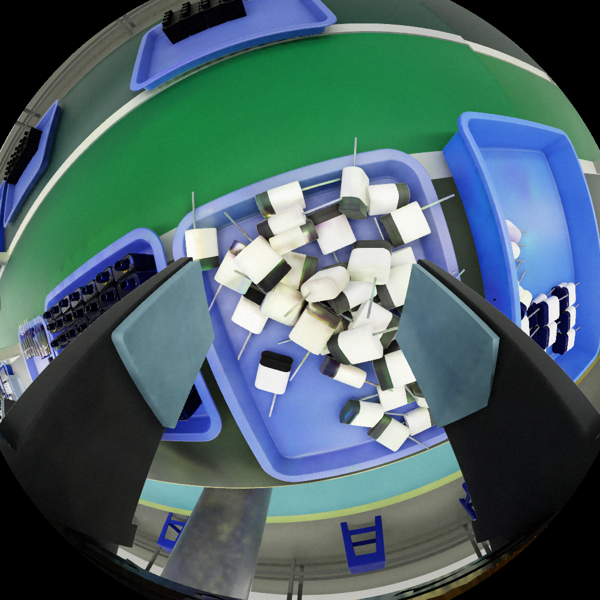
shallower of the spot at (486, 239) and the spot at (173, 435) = The spot at (486, 239)
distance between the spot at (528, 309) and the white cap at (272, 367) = 41.0 centimetres
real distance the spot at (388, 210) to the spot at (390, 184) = 3.0 centimetres
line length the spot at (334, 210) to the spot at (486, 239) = 19.7 centimetres
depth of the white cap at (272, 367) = 26.4 centimetres
